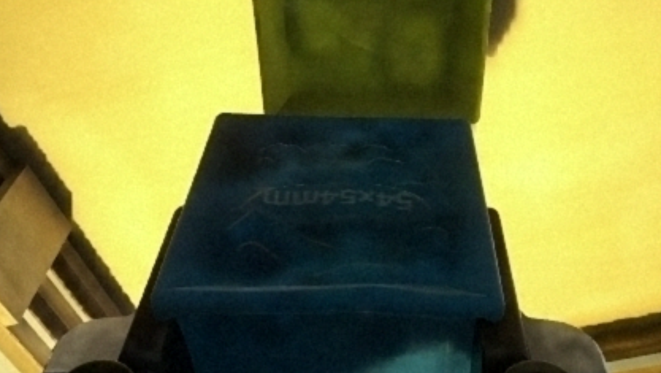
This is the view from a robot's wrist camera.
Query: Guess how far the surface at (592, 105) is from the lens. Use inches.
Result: 8.8 in
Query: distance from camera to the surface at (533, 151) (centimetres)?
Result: 23.5 cm
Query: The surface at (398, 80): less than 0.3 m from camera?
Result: yes
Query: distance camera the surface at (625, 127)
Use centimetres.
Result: 22.7 cm
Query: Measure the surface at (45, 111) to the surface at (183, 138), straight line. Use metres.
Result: 0.045 m
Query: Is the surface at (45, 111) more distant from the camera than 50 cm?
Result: no
